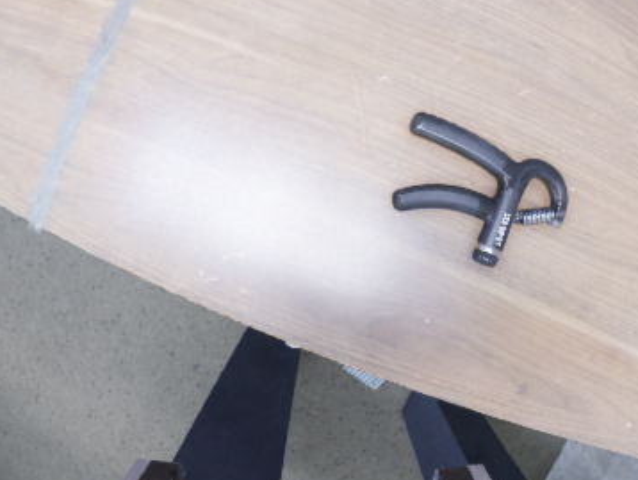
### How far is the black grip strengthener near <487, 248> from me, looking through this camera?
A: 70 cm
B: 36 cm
B

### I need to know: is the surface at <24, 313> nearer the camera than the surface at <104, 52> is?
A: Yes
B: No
B

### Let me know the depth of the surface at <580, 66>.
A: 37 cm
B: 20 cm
A

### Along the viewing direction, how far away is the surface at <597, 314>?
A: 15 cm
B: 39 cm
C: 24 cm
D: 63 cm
B

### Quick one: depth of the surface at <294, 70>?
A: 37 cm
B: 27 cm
A

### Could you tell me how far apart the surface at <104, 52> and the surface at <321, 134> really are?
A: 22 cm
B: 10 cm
A

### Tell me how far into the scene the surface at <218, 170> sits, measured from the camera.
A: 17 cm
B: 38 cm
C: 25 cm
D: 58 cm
B

